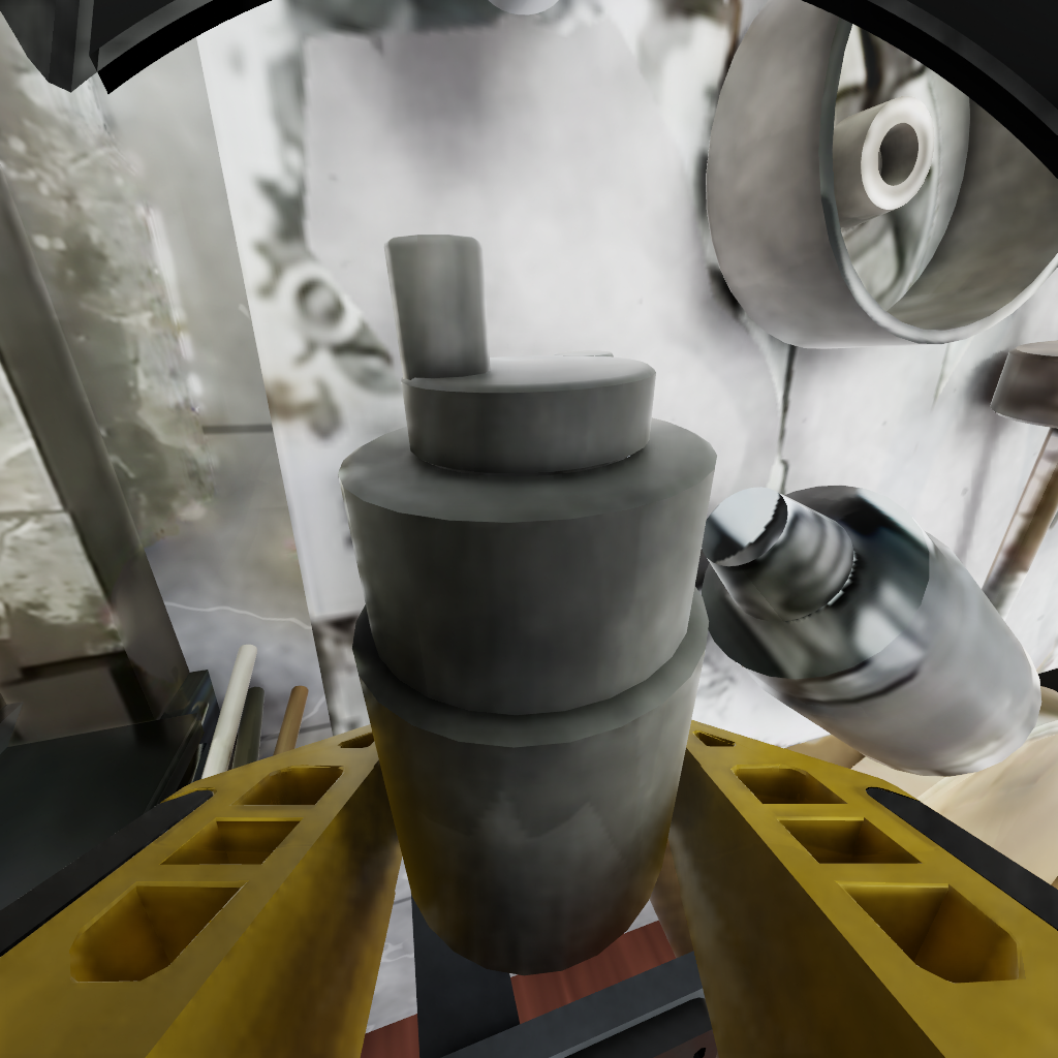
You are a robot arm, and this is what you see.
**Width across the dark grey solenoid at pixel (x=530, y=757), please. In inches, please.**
Side to side, the width of the dark grey solenoid at pixel (x=530, y=757) is about 1.7 in.

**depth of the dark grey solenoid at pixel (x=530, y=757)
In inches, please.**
The depth of the dark grey solenoid at pixel (x=530, y=757) is 1.7 in.

